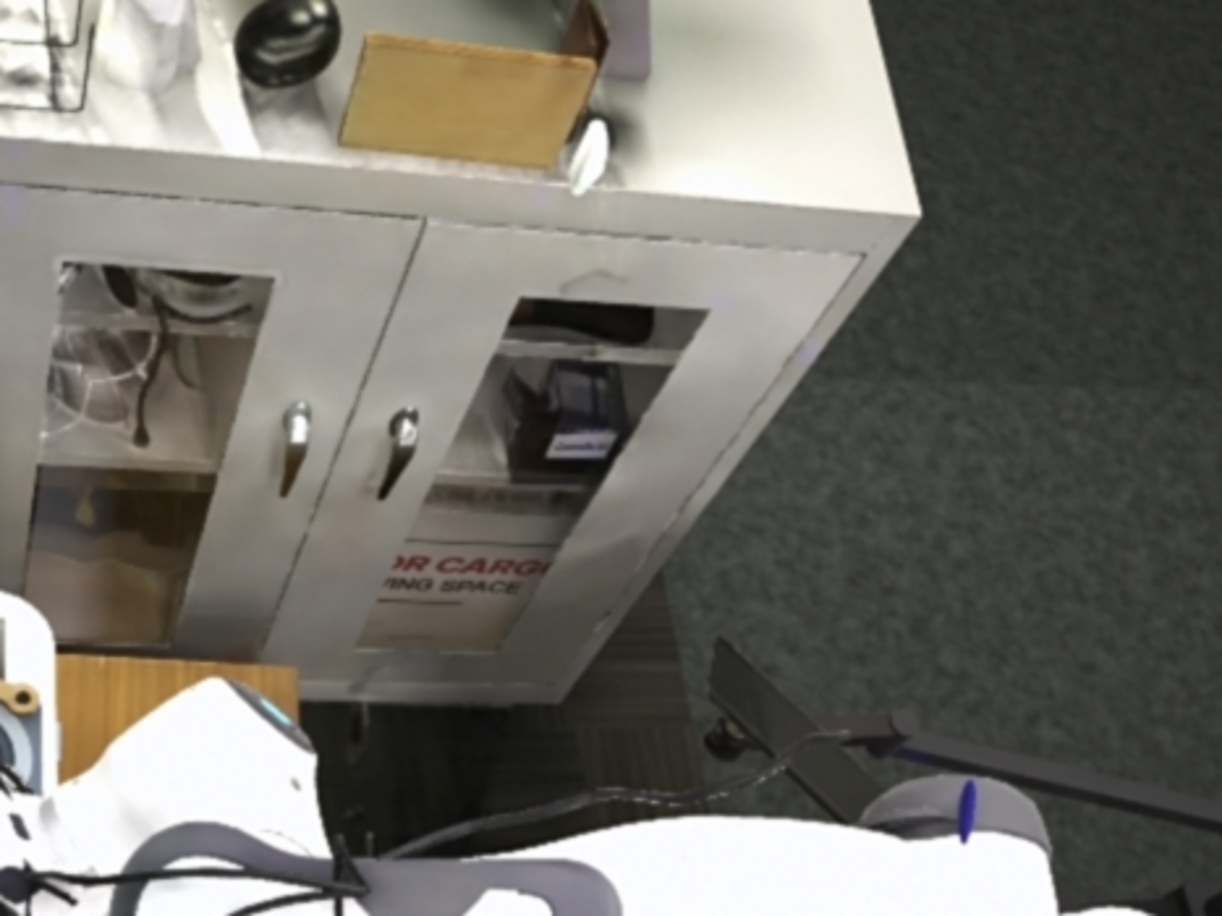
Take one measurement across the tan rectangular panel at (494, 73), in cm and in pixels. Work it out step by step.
Actual size ≈ 19.8 cm
Edge pixels: (358, 58), (593, 84)
Size in pixels = √((593 - 358)² + (84 - 58)²) = 236 px
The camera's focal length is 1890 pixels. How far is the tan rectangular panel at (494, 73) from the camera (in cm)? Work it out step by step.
Depth = focal length × actual size / size in pixels = 1890 × 19.8 / 236 = 158.6 cm
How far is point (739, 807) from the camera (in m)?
2.669
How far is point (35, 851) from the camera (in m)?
1.049
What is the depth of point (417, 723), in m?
2.617
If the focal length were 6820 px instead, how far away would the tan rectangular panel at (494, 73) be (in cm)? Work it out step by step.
Depth = focal length × actual size / size in pixels = 6820 × 19.8 / 236 = 572.2 cm
